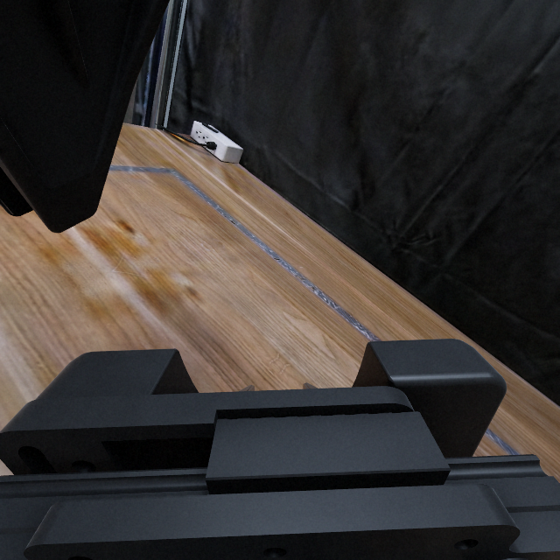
**does the white box located at (219,150) sit further than 100 cm away from the lens**
no

**I'd like to know the distance between the white box located at (219,150) and the point at (329,241). A rough figure will do.**
The segment joining the white box located at (219,150) and the point at (329,241) has a length of 39 cm.

**Who is nearer to the camera, the point at (215,30) or the point at (486,165)?**
Measured from the camera, the closer of the point at (215,30) and the point at (486,165) is the point at (486,165).

**Report the depth value at the point at (396,147). A rough figure will do.**
The estimated depth of the point at (396,147) from the camera is 56 cm.

